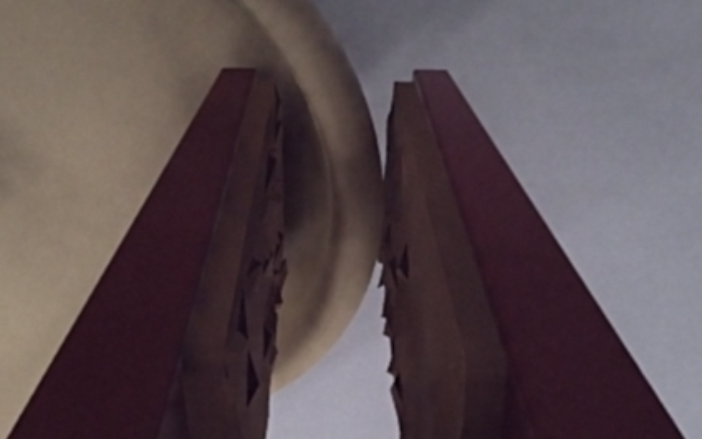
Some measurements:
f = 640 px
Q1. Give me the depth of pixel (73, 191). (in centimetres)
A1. 7.7 centimetres.

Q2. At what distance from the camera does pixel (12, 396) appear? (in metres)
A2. 0.100 metres.

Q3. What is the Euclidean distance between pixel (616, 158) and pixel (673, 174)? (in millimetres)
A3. 10 millimetres.

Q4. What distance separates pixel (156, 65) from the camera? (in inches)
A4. 2.6 inches.

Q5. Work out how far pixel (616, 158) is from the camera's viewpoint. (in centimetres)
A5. 10.9 centimetres.

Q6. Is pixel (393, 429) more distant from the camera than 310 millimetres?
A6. No.

